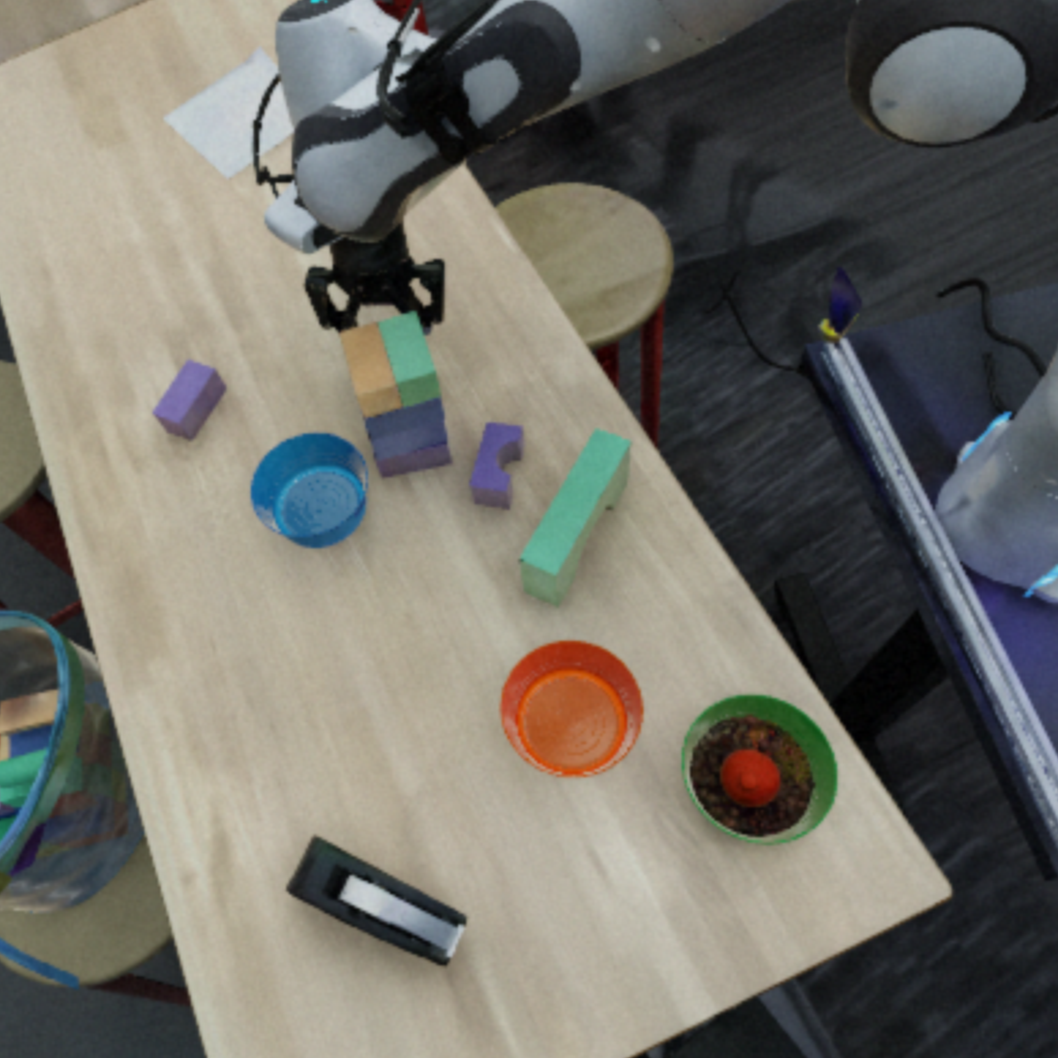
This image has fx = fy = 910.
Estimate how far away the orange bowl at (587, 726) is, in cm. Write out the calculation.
Actual size ≈ 12.2 cm
Opposite edges: (499, 708), (643, 708)
Size in pixels = 643 - 499 = 144 px
Distance = focal length × actual size / size in pixels = 910 × 12.2 / 144 = 77.1 cm
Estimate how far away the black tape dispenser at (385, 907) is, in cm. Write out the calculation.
Actual size ≈ 14.1 cm
Opposite edges: (299, 862), (455, 945)
Size in pixels = √((455 - 299)² + (945 - 862)²) = 177 px
Distance = focal length × actual size / size in pixels = 910 × 14.1 / 177 = 72.5 cm
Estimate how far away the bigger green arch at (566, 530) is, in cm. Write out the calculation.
Actual size ≈ 16.8 cm
Opposite edges: (531, 595), (620, 436)
Size in pixels = √((620 - 531)² + (595 - 436)²) = 182 px
Distance = focal length × actual size / size in pixels = 910 × 16.8 / 182 = 84.0 cm
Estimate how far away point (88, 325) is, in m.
1.098
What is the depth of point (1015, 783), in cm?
83.8
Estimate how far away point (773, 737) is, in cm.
76.3
